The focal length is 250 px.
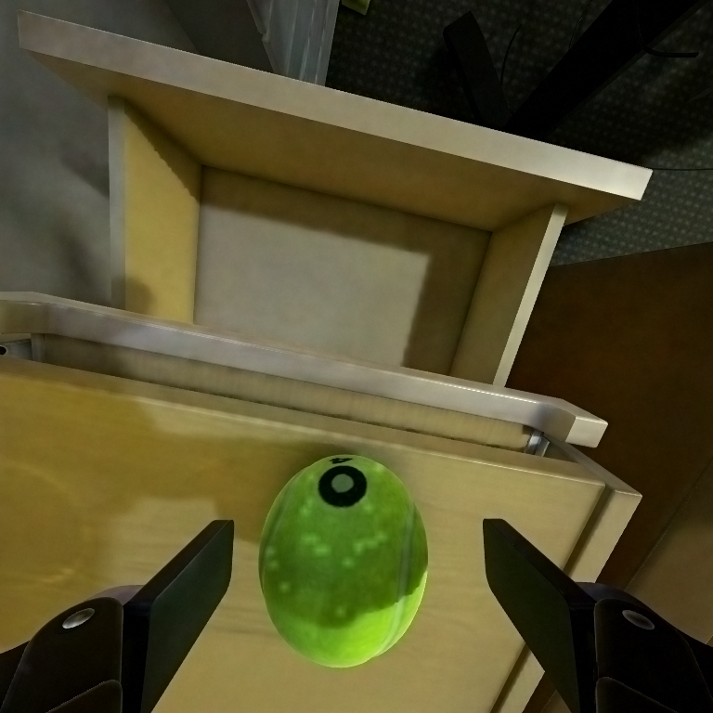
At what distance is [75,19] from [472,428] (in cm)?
48.8

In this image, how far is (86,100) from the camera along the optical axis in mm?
250

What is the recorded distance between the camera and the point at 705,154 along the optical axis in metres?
0.740

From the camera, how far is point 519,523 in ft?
0.477

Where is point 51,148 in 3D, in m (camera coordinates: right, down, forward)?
(-0.279, -0.191, 0.233)

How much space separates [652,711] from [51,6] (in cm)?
47.5

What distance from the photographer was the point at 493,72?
0.631 meters

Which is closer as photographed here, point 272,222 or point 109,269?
point 272,222

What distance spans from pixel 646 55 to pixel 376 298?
44.69 inches

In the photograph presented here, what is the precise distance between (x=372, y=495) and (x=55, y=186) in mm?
391

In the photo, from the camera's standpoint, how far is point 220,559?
0.262 feet

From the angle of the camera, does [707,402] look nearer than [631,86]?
Yes

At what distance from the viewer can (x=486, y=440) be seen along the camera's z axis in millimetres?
183

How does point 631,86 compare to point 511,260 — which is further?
point 631,86

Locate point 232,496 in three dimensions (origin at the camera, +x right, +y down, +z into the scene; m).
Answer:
(-0.068, 0.077, 0.141)

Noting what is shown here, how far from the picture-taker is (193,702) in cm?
18.1

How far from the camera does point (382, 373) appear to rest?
0.544 ft
